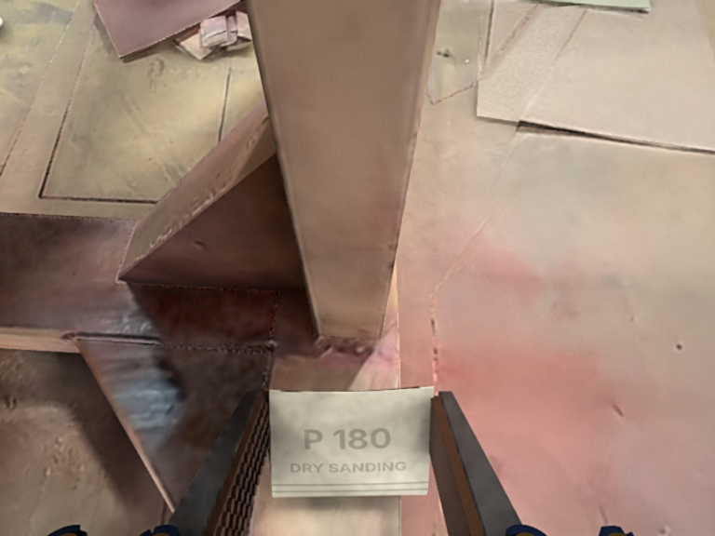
The folded scraps seen at (229, 25) sits 32.6 centimeters from the gripper's fingertips.
